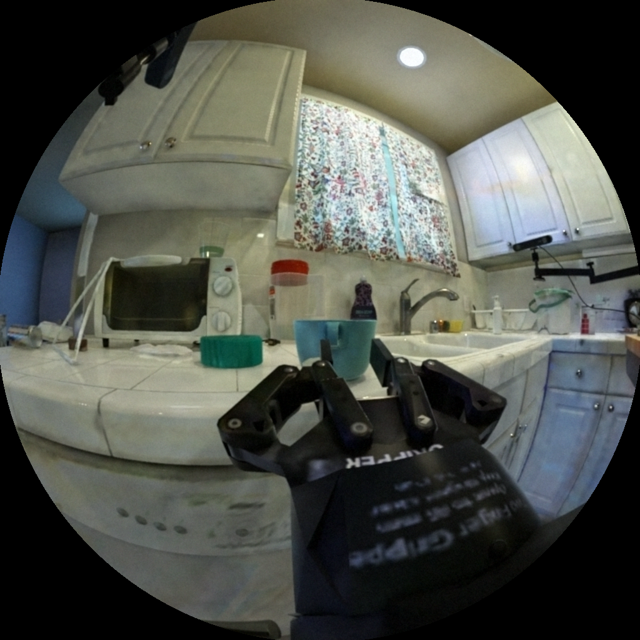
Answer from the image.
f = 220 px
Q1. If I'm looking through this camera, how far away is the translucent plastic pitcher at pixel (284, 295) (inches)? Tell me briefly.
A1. In camera coordinates, the translucent plastic pitcher at pixel (284, 295) has a depth of 24.8 inches.

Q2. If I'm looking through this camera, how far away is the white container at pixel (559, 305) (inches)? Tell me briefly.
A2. In camera coordinates, the white container at pixel (559, 305) has a depth of 24.7 inches.

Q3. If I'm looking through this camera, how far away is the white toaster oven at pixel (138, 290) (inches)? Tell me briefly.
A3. In camera coordinates, the white toaster oven at pixel (138, 290) has a depth of 14.7 inches.

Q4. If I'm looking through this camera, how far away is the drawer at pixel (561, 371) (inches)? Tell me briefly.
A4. In camera coordinates, the drawer at pixel (561, 371) has a depth of 19.7 inches.

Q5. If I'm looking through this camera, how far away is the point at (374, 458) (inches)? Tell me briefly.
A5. In camera coordinates, the point at (374, 458) has a depth of 2.5 inches.

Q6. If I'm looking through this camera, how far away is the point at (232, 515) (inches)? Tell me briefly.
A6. In camera coordinates, the point at (232, 515) has a depth of 5.4 inches.

